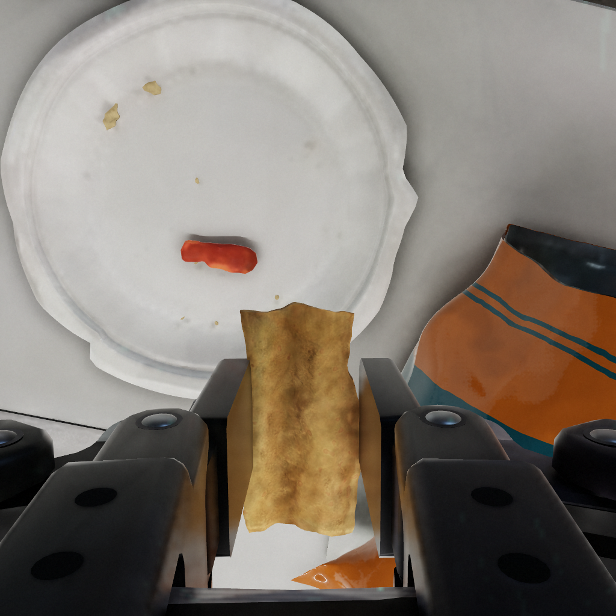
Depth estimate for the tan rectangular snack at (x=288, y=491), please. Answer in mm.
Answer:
It's roughly 125 millimetres from the lens.
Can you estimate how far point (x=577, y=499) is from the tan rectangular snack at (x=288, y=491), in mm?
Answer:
Around 69 millimetres.
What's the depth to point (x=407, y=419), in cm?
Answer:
I'd say 7.6 centimetres.
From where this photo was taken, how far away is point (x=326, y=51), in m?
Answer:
Maybe 0.210 metres.
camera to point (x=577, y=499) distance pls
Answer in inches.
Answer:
About 2.6 inches from the camera.
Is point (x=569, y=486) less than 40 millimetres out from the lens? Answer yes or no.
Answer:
no
